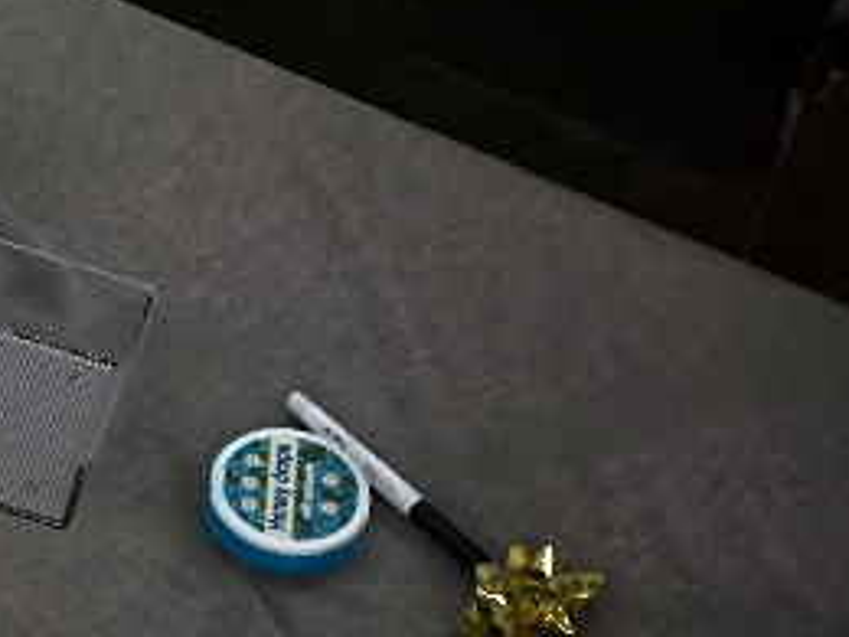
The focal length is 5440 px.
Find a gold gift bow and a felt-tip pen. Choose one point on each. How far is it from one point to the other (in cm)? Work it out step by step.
Gold gift bow: at (524, 612), depth ≈ 256.9 cm
Felt-tip pen: at (403, 491), depth ≈ 262.9 cm
Difference in the image plane ≈ 7.3 cm
Depth difference = 262.9 − 256.9 = 6.0 cm
Straight-line distance = √(difference in the image plane² + depth difference²) = √(7.3² + 6.0²) = 9.4 cm
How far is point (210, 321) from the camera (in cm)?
271.3
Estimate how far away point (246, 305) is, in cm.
272.5
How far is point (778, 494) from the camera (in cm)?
266.7
